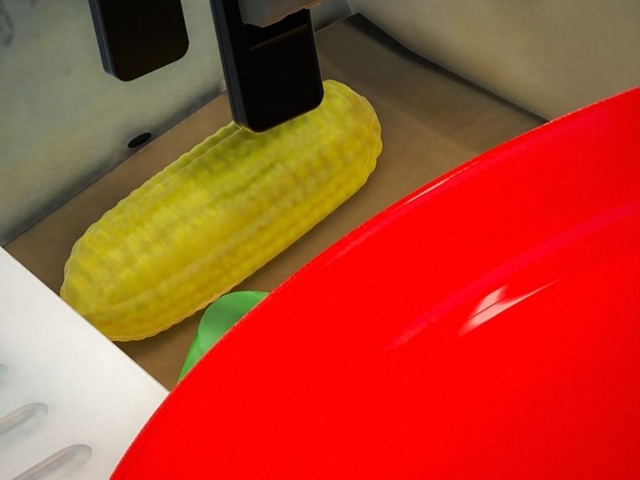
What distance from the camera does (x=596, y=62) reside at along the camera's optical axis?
1.853ft

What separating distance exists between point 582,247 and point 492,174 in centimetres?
1.7

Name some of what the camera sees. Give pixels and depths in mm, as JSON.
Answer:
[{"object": "yellow corn", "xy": [172, 274], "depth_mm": 580}]

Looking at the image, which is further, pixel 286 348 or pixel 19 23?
pixel 19 23

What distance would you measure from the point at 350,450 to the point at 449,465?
1.8 centimetres

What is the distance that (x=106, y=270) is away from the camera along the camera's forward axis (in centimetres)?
57.8

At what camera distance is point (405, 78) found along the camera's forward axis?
0.653 m

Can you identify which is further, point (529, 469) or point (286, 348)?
point (286, 348)

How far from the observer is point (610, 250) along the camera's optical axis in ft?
1.207

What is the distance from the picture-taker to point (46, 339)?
1.363 ft

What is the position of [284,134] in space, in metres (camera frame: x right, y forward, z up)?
(-0.008, 0.595, 0.025)

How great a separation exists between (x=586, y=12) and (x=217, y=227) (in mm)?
99

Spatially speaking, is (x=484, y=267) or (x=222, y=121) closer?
(x=484, y=267)

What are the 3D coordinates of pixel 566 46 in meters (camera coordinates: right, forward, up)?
(0.056, 0.575, 0.044)

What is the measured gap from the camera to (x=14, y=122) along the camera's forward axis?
65.6 cm

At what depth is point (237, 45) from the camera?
1.810ft

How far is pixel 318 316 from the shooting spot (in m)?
0.357

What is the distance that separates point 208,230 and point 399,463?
0.810ft
